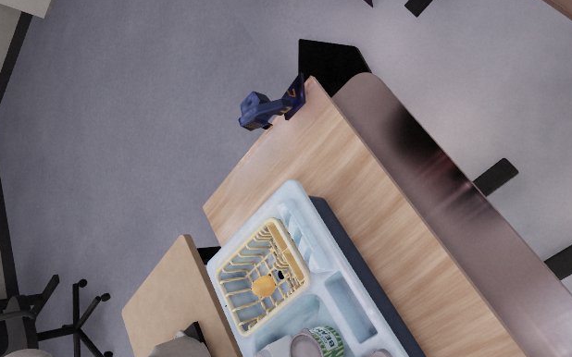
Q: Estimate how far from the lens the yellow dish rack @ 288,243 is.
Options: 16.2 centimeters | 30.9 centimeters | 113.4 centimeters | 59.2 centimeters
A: 59.2 centimeters
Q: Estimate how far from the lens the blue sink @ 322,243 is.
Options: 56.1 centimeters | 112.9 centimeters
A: 56.1 centimeters
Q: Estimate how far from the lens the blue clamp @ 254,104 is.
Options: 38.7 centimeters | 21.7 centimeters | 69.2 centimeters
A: 69.2 centimeters
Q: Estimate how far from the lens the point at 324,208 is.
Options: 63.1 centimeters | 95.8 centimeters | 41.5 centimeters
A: 63.1 centimeters
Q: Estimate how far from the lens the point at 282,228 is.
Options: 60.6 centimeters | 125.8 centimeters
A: 60.6 centimeters
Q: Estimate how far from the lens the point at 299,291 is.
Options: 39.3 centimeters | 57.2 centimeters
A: 57.2 centimeters
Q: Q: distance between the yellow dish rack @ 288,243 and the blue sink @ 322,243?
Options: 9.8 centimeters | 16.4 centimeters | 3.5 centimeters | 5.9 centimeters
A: 5.9 centimeters
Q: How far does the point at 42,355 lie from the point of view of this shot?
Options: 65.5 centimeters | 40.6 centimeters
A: 65.5 centimeters
